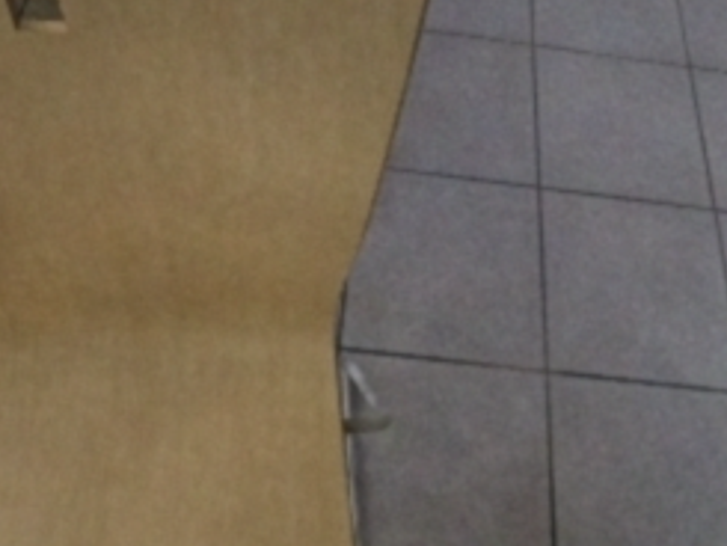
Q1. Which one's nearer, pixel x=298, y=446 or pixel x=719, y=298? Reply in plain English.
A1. That's pixel x=298, y=446.

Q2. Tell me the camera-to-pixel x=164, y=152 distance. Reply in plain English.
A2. Roughly 441mm from the viewpoint.

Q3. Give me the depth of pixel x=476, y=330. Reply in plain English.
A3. The camera is 1109mm from pixel x=476, y=330.

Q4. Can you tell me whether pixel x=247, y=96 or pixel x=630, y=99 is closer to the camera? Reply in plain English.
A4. Should be pixel x=247, y=96.

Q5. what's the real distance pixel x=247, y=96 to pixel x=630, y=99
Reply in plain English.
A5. It comes to 1068mm.

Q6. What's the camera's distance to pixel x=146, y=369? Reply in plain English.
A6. Looks like 608mm.

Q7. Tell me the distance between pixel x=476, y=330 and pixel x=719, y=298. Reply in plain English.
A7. Looks like 396mm.

